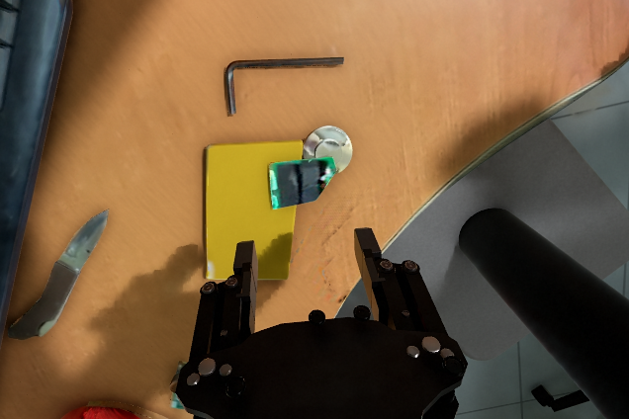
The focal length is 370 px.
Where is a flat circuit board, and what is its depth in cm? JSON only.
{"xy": [316, 171], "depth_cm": 22.6}
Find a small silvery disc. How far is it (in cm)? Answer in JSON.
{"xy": [325, 143], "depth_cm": 22.4}
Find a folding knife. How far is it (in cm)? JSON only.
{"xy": [38, 323], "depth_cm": 26.3}
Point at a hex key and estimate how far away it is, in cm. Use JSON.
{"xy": [250, 62], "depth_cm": 21.2}
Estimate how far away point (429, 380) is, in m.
0.11
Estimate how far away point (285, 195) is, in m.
0.23
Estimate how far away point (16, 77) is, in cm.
19.9
